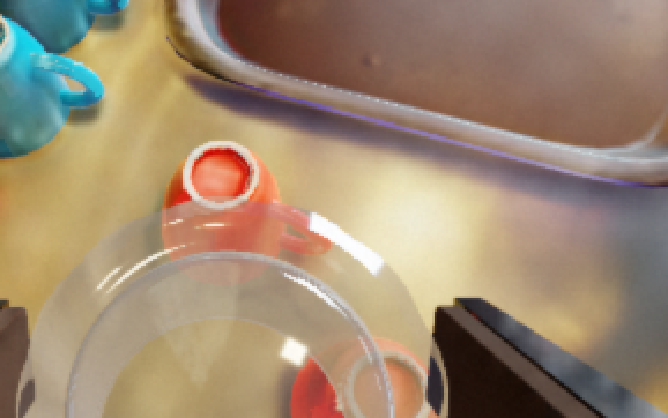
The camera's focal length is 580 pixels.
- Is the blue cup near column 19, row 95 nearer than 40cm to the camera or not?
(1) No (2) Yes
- (2) Yes
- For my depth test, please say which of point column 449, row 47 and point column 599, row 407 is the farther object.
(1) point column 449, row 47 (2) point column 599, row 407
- (1) point column 449, row 47
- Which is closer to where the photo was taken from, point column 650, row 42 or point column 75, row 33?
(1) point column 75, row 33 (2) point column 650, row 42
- (1) point column 75, row 33
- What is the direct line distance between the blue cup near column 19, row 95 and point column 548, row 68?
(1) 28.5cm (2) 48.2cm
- (1) 28.5cm
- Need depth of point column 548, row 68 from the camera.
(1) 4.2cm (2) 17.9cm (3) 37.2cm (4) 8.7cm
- (3) 37.2cm
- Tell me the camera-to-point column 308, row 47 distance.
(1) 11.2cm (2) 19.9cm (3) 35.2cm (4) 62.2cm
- (3) 35.2cm
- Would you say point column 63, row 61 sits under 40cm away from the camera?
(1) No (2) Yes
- (2) Yes
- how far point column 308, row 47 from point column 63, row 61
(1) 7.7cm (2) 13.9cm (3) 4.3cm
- (2) 13.9cm
